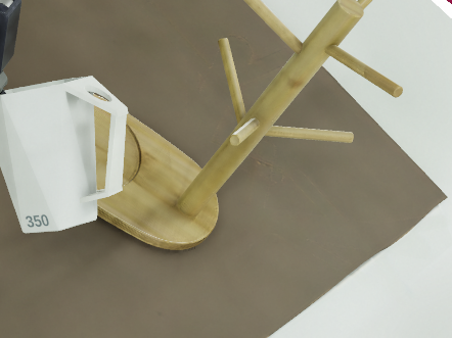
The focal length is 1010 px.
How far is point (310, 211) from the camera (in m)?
1.08
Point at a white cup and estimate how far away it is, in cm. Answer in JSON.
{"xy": [33, 157], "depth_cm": 72.2}
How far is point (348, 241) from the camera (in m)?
1.08
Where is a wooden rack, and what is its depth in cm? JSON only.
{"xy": [182, 213], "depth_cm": 98.1}
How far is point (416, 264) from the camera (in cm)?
110.6
